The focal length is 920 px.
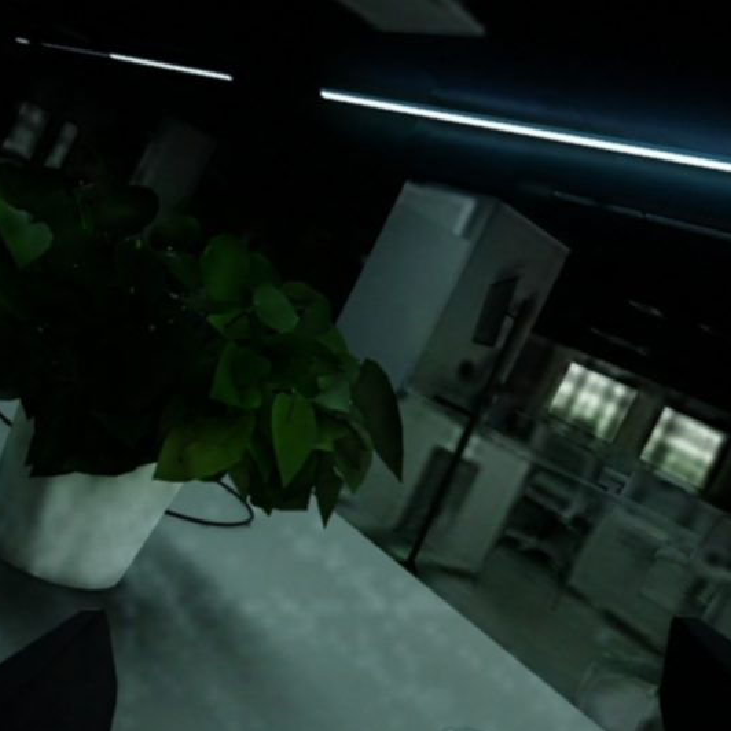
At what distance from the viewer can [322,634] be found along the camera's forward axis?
3.044ft

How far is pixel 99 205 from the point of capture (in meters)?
0.72

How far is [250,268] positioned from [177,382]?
0.19 meters

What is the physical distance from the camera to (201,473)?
62.9 centimetres

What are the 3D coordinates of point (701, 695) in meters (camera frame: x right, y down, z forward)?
(0.037, 0.036, 0.100)

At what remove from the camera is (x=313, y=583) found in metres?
1.08

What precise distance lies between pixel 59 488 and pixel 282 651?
0.832 feet

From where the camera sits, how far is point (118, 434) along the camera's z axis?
22.90 inches

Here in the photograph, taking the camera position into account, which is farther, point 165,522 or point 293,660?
point 165,522

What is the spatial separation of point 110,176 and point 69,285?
157mm

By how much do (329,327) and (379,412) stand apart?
0.11 metres

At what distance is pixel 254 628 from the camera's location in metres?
0.86

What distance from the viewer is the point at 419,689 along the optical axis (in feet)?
2.98

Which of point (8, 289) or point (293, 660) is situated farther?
point (293, 660)

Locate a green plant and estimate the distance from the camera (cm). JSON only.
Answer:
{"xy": [6, 279], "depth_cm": 59.3}

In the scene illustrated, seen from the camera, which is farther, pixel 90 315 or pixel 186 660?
pixel 186 660

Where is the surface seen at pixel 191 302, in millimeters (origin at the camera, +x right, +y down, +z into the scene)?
(-126, -45, 667)

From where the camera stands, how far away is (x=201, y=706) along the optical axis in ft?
2.19
